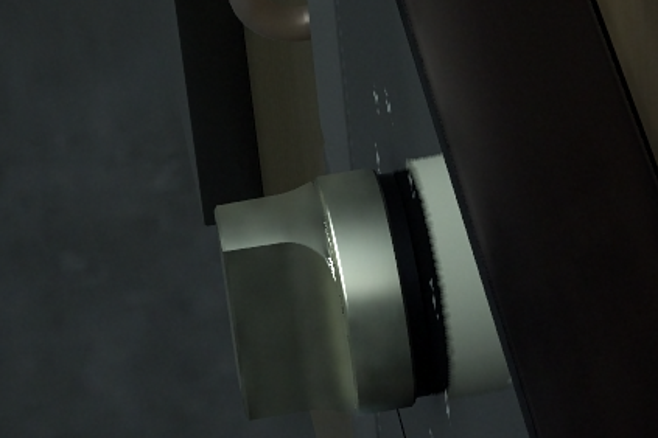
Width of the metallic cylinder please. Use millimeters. Just about 30 mm.
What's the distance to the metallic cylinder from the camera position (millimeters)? That's 551 mm.
